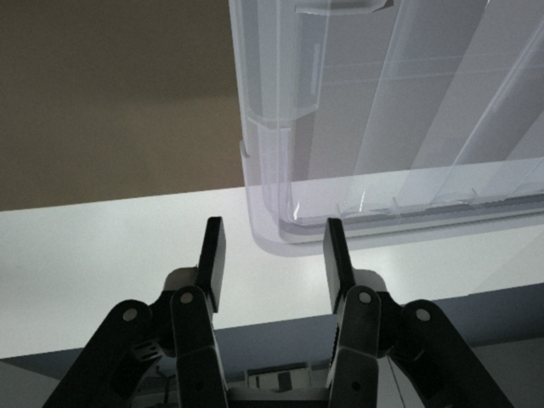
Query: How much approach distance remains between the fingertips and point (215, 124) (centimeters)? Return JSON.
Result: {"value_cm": 21.4}
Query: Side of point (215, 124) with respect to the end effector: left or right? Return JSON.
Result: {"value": "left"}
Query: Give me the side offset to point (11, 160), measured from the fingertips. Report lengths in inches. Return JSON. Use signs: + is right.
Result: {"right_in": -11.7}
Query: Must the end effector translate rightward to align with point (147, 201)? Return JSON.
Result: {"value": false}
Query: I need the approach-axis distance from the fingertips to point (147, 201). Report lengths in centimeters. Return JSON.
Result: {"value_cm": 22.1}
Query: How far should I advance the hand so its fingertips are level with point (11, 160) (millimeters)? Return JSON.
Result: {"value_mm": 188}
